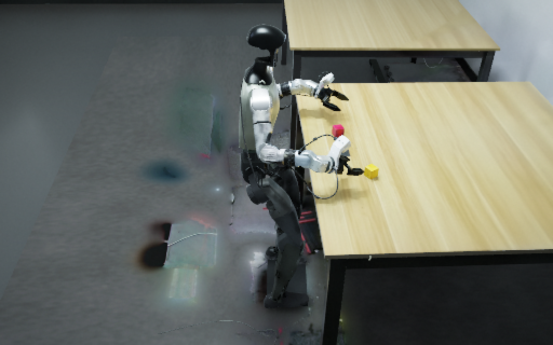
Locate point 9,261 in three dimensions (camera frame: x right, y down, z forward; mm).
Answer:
(-1342, 447, 2773)

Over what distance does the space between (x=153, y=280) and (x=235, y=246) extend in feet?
1.50

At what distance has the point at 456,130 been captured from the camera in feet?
7.84

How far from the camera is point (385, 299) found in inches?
103.03

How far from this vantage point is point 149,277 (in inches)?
106.32

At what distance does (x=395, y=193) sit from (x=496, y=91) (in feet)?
3.42

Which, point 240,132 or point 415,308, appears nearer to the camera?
point 240,132

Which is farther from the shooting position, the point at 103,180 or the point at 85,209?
the point at 103,180

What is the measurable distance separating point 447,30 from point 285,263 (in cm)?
183.3

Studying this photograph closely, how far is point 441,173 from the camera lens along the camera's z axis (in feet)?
7.00

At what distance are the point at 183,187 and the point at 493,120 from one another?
1.76 meters

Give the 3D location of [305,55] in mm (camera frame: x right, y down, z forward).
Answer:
(162, -662, 3119)

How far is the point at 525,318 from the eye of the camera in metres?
2.54

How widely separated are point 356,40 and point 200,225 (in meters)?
1.38

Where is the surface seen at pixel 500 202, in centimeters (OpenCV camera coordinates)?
(81.0, 10.7, 199.6)

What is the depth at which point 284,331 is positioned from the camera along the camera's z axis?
8.055 ft

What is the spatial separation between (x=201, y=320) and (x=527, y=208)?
1.45 meters

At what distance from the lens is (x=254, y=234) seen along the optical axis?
2965 millimetres

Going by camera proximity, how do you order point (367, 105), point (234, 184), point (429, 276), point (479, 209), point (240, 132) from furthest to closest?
point (234, 184)
point (429, 276)
point (367, 105)
point (240, 132)
point (479, 209)

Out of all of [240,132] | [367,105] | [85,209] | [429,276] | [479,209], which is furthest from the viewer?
[85,209]

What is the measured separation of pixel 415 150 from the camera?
7.416 ft

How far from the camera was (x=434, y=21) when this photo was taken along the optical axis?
3.45m

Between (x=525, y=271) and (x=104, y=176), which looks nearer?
(x=525, y=271)
